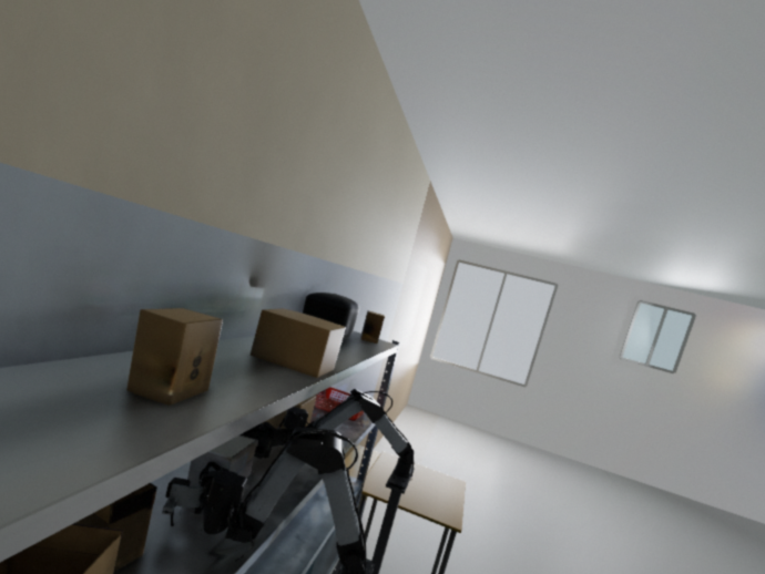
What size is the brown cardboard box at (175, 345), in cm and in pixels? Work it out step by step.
Physical size ~ 18.1 cm
Edge pixels: (163, 403), (183, 308)
Apparent size = sqrt((183 - 163)**2 + (403 - 308)**2) = 97 px
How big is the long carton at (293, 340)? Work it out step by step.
Physical size ~ 24.2 cm
Edge pixels: (256, 330), (338, 353)
Apparent size = sqrt((338 - 256)**2 + (353 - 330)**2) = 85 px
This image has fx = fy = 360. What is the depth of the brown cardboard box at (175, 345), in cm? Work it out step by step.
Distance from the camera = focal length * physical size / apparent size = 360 * 18.1 / 97 = 67.2 cm
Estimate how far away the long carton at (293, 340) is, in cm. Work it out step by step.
Distance from the camera = focal length * physical size / apparent size = 360 * 24.2 / 85 = 102.5 cm
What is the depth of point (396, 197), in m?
2.460
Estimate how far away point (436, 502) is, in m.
2.184
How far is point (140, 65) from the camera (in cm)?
69.5
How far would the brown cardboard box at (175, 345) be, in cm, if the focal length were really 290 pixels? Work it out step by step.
Distance from the camera = focal length * physical size / apparent size = 290 * 18.1 / 97 = 54.1 cm
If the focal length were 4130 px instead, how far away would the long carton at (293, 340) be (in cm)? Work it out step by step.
Distance from the camera = focal length * physical size / apparent size = 4130 * 24.2 / 85 = 1175.8 cm
